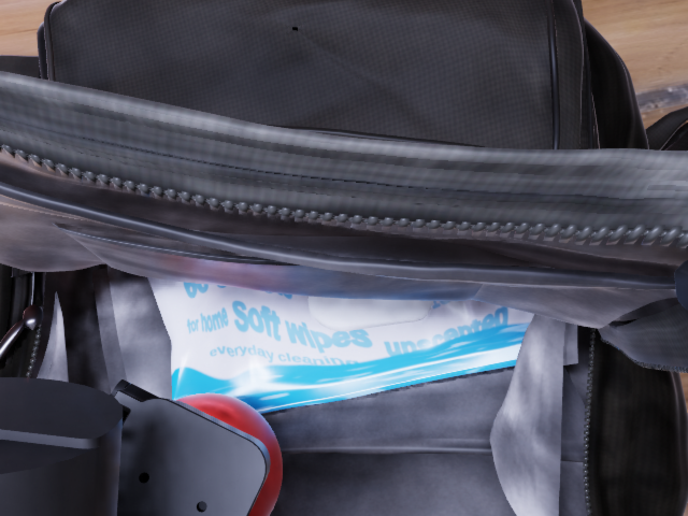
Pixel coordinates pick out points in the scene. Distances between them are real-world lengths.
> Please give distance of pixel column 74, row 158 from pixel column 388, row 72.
Looks like 23.5 cm.
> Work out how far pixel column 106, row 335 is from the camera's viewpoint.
It's roughly 41.2 cm from the lens.
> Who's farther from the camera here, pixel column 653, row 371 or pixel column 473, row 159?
I'd go with pixel column 653, row 371.
